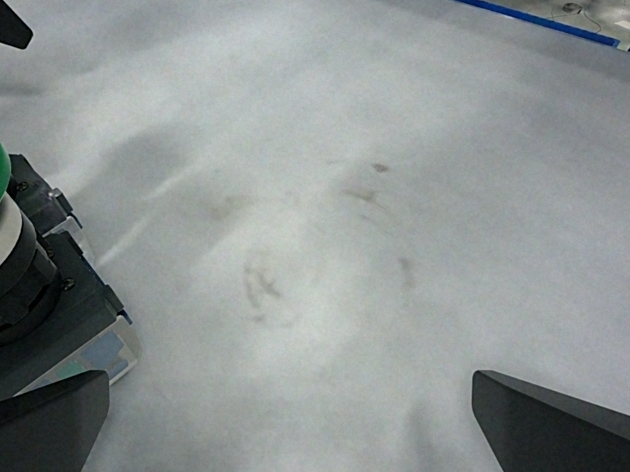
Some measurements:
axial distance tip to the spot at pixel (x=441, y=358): 3.2 cm
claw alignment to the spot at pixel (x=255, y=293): left by 1.2 cm; up by 1.1 cm
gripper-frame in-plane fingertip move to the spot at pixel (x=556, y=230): right by 10.7 cm; up by 3.2 cm
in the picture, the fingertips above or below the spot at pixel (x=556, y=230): below
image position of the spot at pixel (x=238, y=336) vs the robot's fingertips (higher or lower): higher
